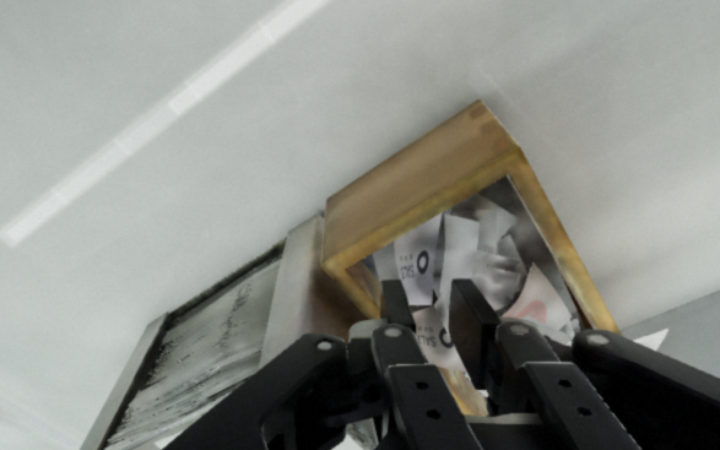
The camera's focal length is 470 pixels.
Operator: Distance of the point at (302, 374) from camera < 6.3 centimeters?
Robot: no
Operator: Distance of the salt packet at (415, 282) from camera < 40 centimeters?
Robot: yes
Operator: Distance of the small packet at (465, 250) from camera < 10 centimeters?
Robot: no
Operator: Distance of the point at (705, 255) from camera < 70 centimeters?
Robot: yes
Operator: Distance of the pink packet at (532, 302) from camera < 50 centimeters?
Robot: yes
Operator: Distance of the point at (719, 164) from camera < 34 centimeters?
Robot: yes
